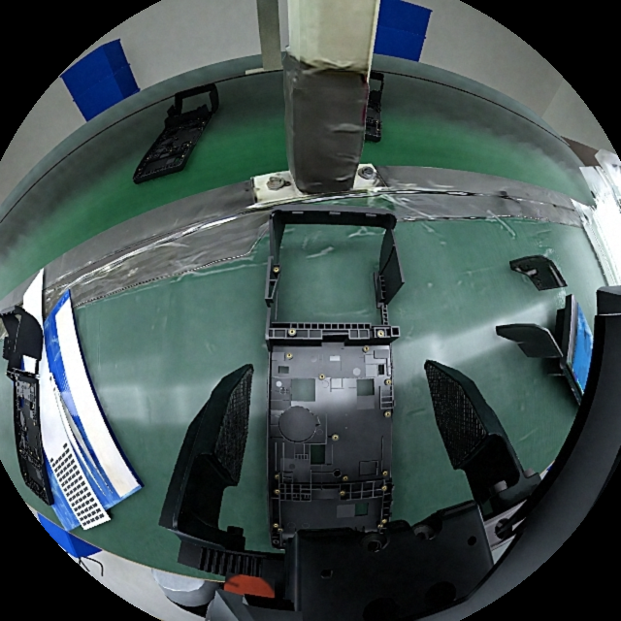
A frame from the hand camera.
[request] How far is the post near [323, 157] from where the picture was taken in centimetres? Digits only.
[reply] 14.9
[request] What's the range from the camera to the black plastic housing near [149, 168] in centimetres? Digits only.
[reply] 21.7
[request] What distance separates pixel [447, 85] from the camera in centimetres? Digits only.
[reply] 38.1
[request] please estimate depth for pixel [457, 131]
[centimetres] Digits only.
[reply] 26.2
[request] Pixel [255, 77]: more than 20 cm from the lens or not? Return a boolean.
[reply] True
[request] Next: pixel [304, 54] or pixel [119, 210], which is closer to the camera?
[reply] pixel [304, 54]
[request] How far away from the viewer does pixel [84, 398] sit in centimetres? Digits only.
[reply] 12.4
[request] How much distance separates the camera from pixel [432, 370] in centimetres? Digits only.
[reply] 9.9
